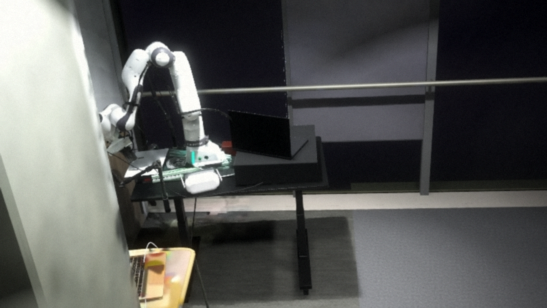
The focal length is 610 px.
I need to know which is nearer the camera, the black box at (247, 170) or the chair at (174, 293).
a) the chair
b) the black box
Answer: a) the chair
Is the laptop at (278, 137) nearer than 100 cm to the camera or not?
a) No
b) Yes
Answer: a) No
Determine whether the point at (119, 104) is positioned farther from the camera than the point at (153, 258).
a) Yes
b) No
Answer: a) Yes
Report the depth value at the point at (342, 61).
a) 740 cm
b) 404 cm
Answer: b) 404 cm
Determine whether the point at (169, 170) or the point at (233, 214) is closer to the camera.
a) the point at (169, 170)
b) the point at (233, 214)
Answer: a) the point at (169, 170)
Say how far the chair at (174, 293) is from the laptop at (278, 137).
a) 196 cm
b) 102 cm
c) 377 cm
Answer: b) 102 cm
